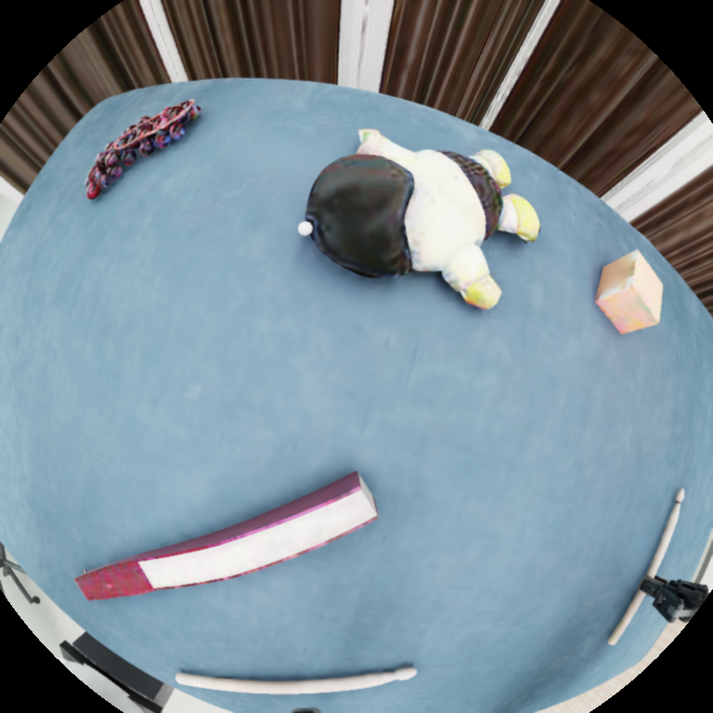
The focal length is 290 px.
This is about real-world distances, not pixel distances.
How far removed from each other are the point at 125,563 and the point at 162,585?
1.57 inches

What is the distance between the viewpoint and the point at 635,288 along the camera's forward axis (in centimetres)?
16.1

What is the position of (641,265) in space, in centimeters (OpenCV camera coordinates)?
(25.6, -8.1, 16.6)

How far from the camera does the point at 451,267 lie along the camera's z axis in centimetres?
17.9

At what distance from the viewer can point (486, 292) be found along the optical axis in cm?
18.0

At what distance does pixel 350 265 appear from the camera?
0.545 ft

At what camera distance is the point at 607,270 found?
0.208 metres

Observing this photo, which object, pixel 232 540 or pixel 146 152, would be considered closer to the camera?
pixel 232 540

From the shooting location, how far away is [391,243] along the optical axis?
0.152 m

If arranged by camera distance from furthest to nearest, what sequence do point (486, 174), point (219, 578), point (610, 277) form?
point (610, 277) > point (486, 174) > point (219, 578)

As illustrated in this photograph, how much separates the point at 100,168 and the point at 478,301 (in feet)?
1.238

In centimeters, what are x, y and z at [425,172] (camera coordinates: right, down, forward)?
(4.8, -12.7, 17.1)

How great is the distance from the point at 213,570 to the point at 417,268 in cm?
23.8

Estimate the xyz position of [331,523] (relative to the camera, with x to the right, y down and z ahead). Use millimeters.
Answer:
(-13, 90, 140)

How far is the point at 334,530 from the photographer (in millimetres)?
139

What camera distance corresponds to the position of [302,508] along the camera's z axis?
148 mm

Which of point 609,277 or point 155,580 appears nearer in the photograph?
point 155,580

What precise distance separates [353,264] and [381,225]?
0.029 meters

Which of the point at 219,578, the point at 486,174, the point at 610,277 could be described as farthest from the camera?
the point at 610,277

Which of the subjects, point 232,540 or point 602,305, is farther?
point 602,305

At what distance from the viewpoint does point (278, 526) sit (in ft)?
0.459

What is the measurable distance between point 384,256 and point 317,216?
0.045m
